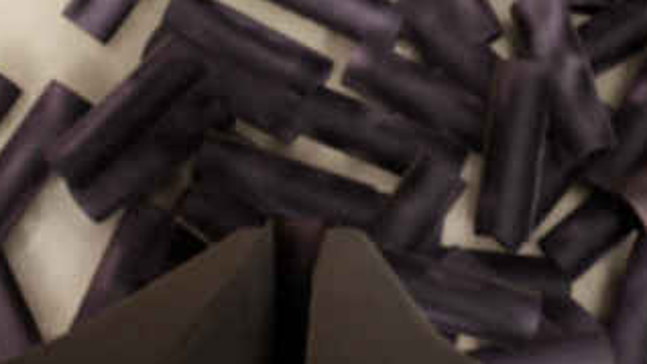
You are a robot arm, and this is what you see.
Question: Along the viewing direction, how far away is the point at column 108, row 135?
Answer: 133 mm

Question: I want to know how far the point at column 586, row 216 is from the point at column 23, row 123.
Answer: 67 mm

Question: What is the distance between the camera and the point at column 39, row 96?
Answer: 139 mm

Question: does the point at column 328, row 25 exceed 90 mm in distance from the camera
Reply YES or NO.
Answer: YES

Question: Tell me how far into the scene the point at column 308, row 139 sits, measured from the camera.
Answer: 142 mm

